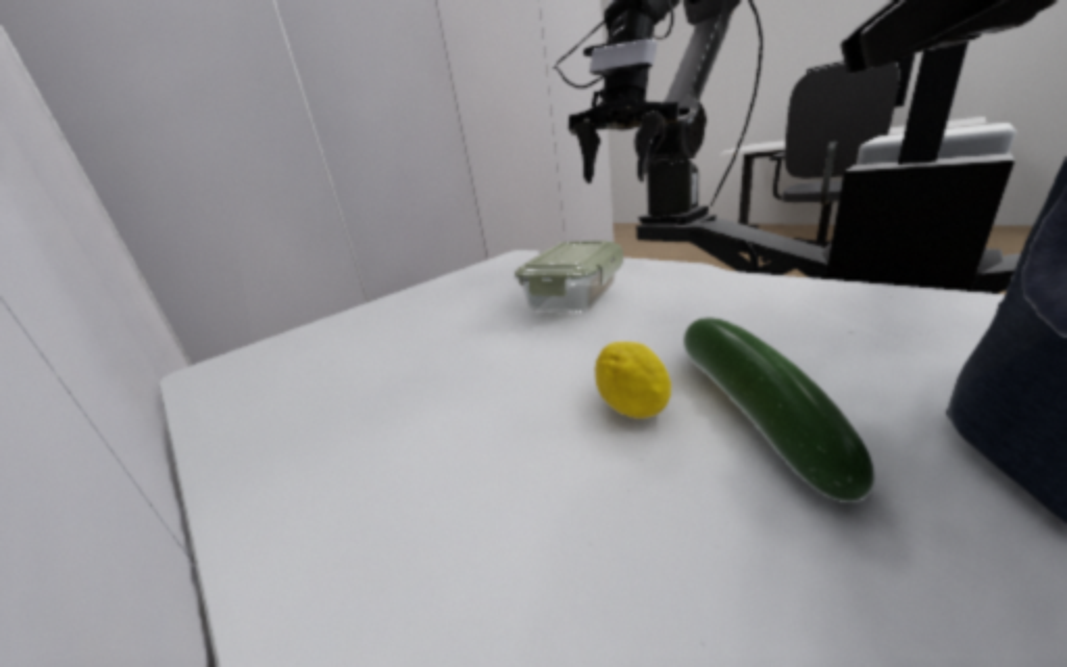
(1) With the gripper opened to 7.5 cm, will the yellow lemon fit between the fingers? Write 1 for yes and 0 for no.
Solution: 1
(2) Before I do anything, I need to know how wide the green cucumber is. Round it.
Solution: 4 cm, roughly.
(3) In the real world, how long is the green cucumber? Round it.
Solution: It's 15 cm long.
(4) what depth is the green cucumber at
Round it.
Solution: Maybe 25 cm.
